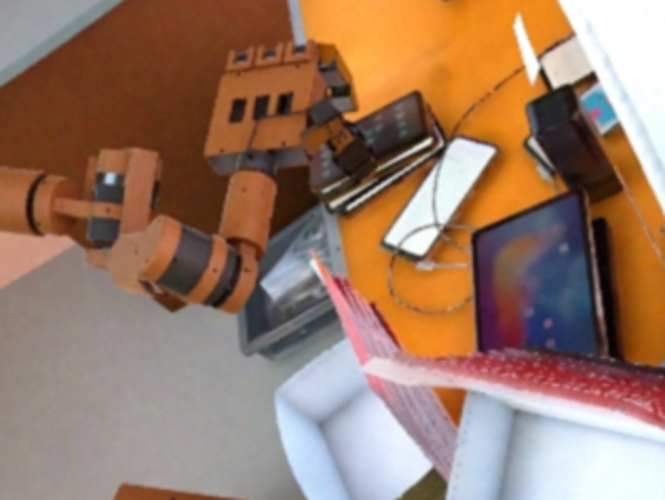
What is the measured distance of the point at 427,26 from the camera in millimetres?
1420

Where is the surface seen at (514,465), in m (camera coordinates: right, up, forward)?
(0.140, -0.167, 0.756)

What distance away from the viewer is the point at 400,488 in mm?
899

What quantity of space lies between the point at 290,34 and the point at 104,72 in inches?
16.22

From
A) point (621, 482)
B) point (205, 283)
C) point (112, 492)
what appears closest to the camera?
point (621, 482)

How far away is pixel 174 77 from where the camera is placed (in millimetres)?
2271

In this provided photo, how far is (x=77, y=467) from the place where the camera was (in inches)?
105.88

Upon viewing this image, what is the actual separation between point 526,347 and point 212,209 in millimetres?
1865

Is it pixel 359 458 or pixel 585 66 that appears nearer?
pixel 359 458

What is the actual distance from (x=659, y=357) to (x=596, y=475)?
25.0cm

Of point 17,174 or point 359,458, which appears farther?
point 17,174

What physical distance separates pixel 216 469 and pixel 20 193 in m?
1.282

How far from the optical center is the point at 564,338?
0.945 m

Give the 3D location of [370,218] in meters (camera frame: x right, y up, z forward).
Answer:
(0.049, 0.040, 1.261)

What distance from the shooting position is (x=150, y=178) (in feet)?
4.040

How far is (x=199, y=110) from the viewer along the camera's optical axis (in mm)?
2343

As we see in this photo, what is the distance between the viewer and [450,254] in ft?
3.766
